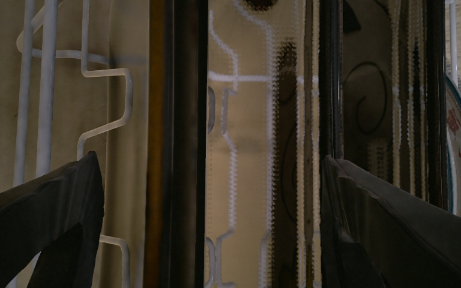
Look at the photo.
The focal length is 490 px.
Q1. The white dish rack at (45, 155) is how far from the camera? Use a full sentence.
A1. Along the camera's viewing axis, the white dish rack at (45, 155) is 0.176 m out.

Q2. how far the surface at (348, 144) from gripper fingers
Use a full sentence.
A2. Measured from the fingertips, the surface at (348, 144) is 0.133 m away.

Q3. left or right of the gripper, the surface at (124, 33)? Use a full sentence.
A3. To reach the surface at (124, 33), the hand has to go left.

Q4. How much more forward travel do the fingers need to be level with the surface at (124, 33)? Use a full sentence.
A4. Looking down the gripper's axis, the fingertips are behind the surface at (124, 33) by 0.172 m.

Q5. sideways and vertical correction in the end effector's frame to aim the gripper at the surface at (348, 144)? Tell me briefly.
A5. The gripper should go 0.057 m right and 0.054 m down.

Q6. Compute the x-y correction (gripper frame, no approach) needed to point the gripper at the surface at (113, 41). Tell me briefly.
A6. Shift 0.064 m left and 0.033 m down.

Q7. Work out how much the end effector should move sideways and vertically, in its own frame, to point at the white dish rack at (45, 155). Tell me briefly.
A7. Go 0.063 m left and 0.032 m down.

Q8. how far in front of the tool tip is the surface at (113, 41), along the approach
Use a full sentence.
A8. The forward offset of the surface at (113, 41) from the gripper's fingertips along the tool axis is 0.191 m.

